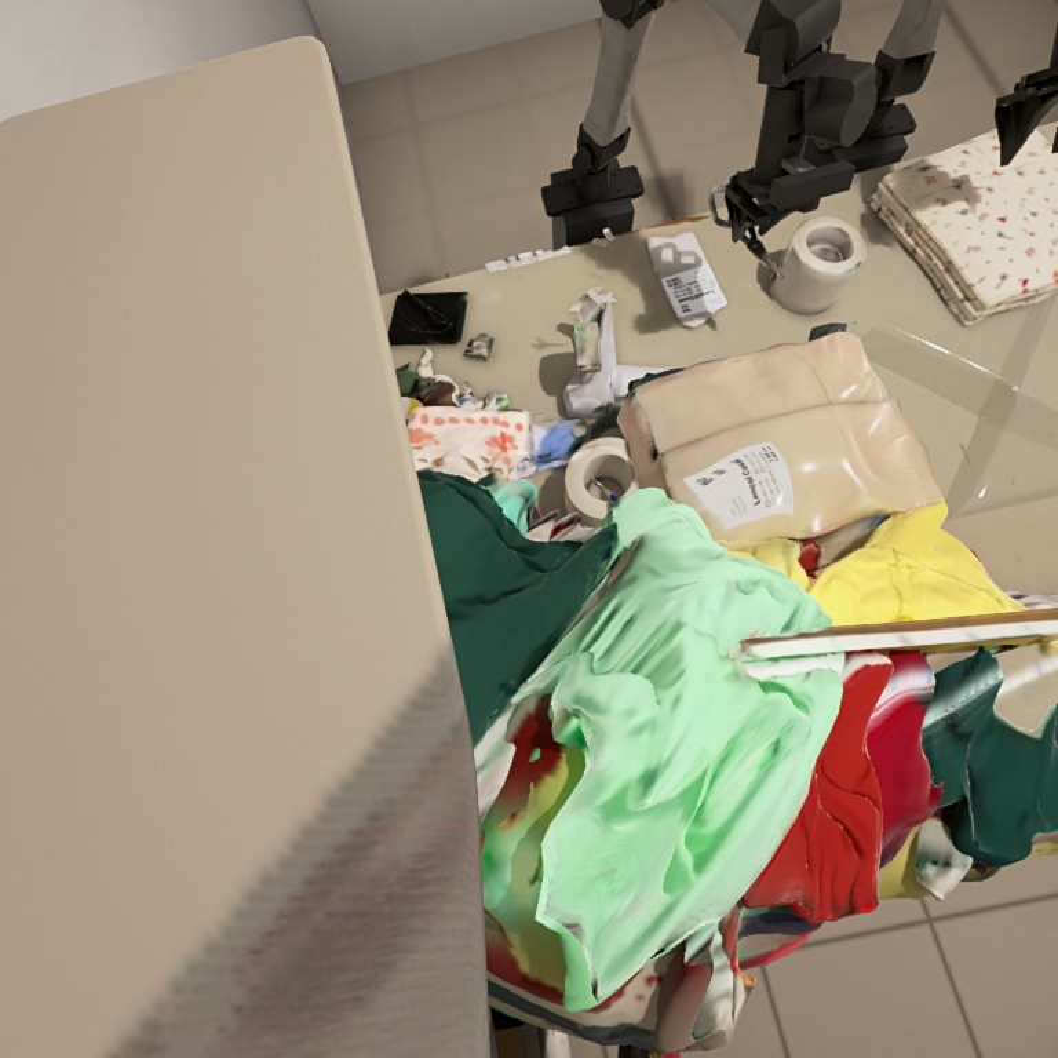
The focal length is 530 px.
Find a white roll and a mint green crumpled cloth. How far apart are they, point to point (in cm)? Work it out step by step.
White roll: pixel (799, 285), depth ~ 90.3 cm
Mint green crumpled cloth: pixel (675, 714), depth ~ 40.8 cm
Gap across the image ~ 66.0 cm
Depth gap = 90.3 - 40.8 = 49.5 cm
Total distance = sqrt(gap across the image**2 + depth gap**2) = sqrt(66.0**2 + 49.5**2) = 82.5 cm
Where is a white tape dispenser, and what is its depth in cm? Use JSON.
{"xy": [594, 387], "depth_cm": 90.1}
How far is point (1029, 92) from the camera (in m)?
0.687
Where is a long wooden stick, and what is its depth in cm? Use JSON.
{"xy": [861, 633], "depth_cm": 47.6}
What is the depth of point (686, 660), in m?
0.415
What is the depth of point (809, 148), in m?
1.111
